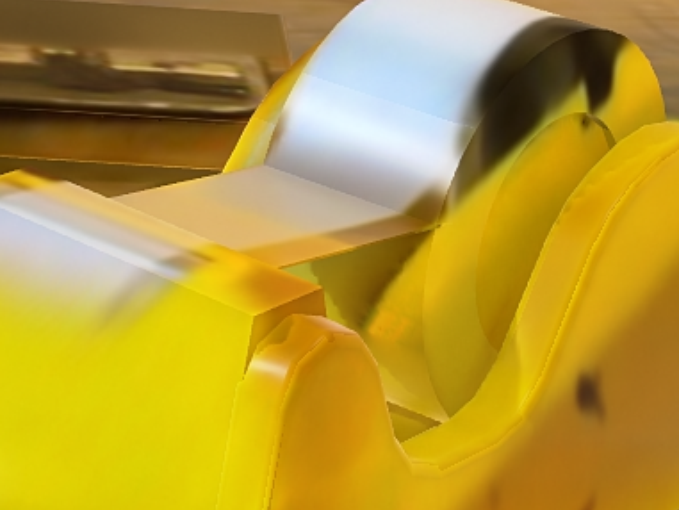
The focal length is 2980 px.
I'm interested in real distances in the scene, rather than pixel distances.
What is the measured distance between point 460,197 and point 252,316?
4.3 cm

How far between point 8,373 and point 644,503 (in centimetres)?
7.4

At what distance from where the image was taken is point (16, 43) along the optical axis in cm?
41.1

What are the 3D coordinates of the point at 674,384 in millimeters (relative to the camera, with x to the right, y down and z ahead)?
(34, 13, 306)

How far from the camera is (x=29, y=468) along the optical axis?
26.8 cm

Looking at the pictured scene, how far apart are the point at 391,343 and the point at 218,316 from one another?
43 mm

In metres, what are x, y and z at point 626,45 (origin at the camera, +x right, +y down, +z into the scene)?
(0.029, -0.021, 0.304)

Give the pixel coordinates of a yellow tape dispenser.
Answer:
(631, 295)

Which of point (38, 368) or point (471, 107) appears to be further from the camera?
point (471, 107)

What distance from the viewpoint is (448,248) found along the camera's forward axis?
0.946 ft

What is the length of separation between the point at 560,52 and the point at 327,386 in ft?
0.18

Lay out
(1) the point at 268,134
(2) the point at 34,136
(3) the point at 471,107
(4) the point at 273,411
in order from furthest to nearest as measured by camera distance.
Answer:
(2) the point at 34,136 → (1) the point at 268,134 → (3) the point at 471,107 → (4) the point at 273,411

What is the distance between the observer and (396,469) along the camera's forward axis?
0.27 metres

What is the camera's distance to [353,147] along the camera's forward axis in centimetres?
29.2

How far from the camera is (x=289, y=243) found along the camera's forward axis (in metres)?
0.27

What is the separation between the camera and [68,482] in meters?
0.27

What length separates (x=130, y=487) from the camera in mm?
261

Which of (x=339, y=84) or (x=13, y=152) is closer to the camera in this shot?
(x=339, y=84)
